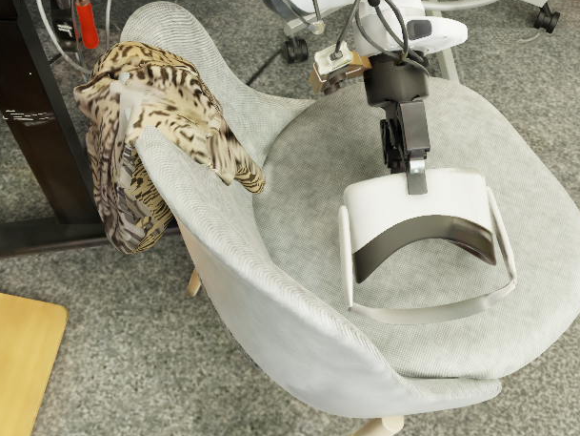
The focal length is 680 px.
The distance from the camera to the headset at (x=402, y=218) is 30.8 in.
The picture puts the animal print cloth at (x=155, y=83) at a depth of 23.1 in.
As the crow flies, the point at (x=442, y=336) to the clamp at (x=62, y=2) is 23.3 in.
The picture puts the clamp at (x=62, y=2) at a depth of 28.4 in.
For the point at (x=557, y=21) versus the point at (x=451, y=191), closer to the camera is the point at (x=451, y=191).
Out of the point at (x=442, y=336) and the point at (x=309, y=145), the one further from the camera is the point at (x=309, y=145).
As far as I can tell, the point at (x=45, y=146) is 43.5 in from the camera.
